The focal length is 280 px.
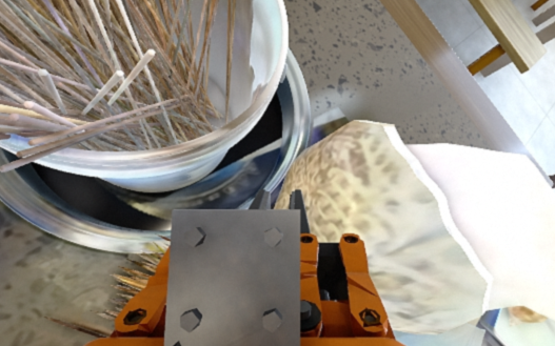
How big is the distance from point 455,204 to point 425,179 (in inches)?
2.80

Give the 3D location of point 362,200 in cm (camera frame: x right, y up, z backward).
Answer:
(8.8, -2.8, -28.0)

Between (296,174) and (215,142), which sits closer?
(215,142)

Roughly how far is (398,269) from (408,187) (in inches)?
3.37

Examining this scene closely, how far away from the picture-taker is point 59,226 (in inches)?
12.12

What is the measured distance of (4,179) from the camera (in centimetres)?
30.8

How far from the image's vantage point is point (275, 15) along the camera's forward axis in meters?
0.250

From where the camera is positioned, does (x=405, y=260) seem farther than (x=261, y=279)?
Yes

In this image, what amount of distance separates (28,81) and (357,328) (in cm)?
25.7

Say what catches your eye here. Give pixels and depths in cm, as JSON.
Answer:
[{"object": "bench", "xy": [500, 19], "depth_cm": 126.2}]

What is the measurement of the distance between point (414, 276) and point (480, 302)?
10.8 cm

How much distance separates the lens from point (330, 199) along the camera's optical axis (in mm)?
285

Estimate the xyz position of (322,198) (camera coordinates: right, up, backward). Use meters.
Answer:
(0.048, -0.026, -0.290)

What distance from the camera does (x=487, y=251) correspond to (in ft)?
1.171

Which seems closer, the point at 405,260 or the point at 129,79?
the point at 129,79

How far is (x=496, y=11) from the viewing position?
4.161ft

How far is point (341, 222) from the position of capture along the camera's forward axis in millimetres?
277

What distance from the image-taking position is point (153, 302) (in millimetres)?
90
